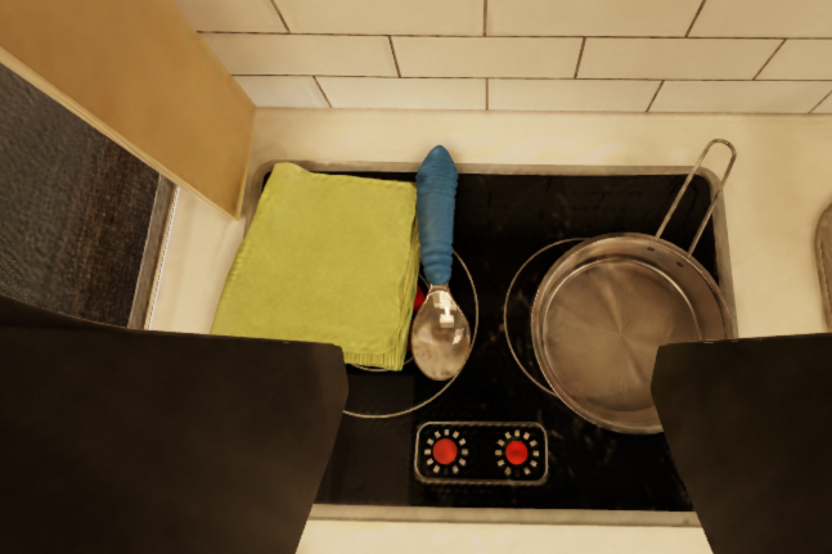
- How long is a straight line from the fingertips to the silver metal pot near column 616, row 314?
- 20.7 centimetres
- Ignoring left-right and up-down, how far ahead of the fingers along the gripper's pointing direction is pixel column 473, row 84?
- 23.8 centimetres
- For pixel column 473, row 84, what's the left/right correction for the gripper?
- Left: 0.9 centimetres
